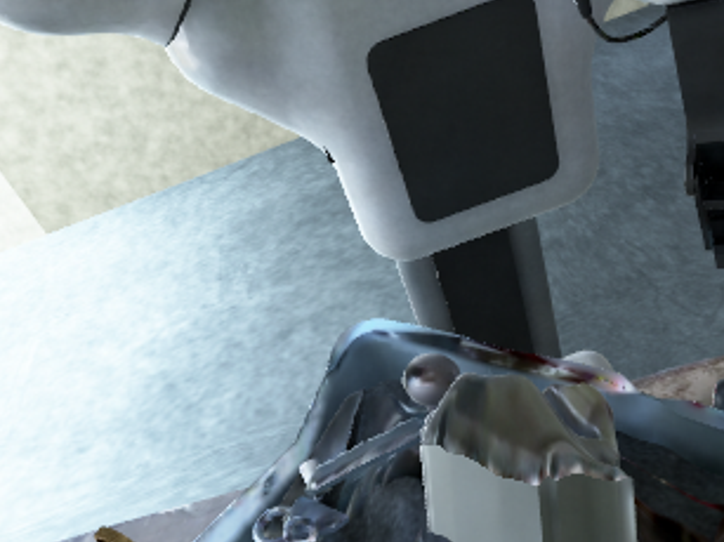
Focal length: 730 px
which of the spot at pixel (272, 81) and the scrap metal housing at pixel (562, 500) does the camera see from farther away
spot at pixel (272, 81)
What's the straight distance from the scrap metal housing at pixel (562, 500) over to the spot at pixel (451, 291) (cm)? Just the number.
56.2
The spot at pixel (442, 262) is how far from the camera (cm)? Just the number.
82.9
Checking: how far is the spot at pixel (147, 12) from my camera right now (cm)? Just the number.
48.7
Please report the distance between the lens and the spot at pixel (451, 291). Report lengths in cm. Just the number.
85.6
